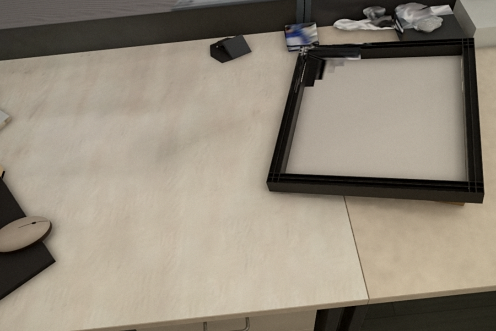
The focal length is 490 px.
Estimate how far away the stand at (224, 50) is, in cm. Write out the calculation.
Real size: about 10.1 cm
Edge pixels: (210, 56), (246, 41)
Size in the image = sqrt((246 - 210)^2 + (56 - 41)^2) = 39 px
Distance = focal length * real size / size in the image = 490 * 10.1 / 39 = 126.9 cm
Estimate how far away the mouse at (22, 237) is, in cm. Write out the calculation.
Real size: about 6.3 cm
Edge pixels: (14, 220), (28, 248)
Size in the image = sqrt((28 - 14)^2 + (248 - 220)^2) = 31 px
Distance = focal length * real size / size in the image = 490 * 6.3 / 31 = 99.6 cm
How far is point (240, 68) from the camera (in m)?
1.24
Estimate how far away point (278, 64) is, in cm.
124.1
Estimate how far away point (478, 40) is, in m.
1.21
